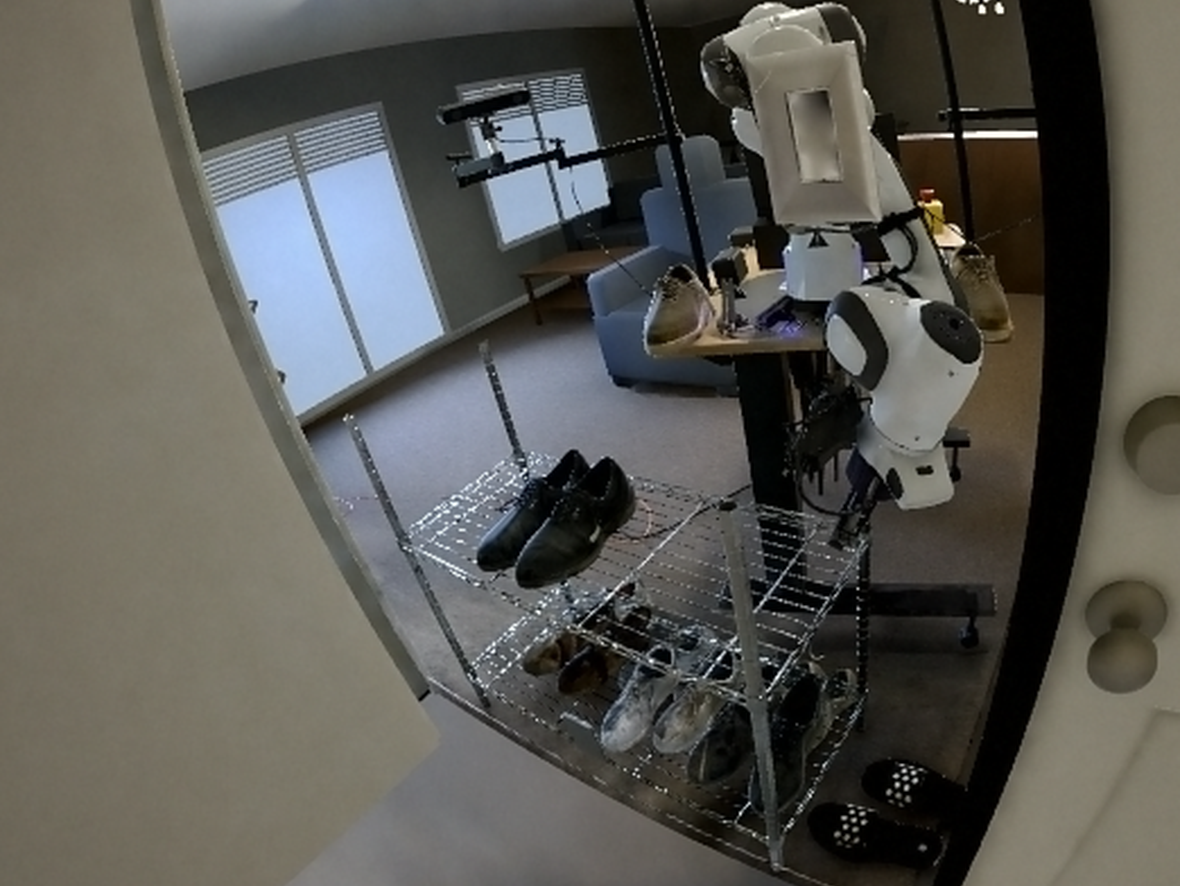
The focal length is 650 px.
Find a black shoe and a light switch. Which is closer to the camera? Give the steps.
Black shoe: pixel (566, 527), depth ~ 113.1 cm
Light switch: pixel (801, 172), depth ~ 41.8 cm
Compare the depths: 41.8 < 113.1
Answer: light switch
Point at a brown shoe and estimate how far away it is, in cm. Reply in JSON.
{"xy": [681, 310], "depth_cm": 118.7}
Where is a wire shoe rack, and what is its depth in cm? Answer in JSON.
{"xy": [744, 604], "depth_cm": 72.5}
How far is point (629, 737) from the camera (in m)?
1.252
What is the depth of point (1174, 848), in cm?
40.0
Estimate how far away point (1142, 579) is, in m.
0.338
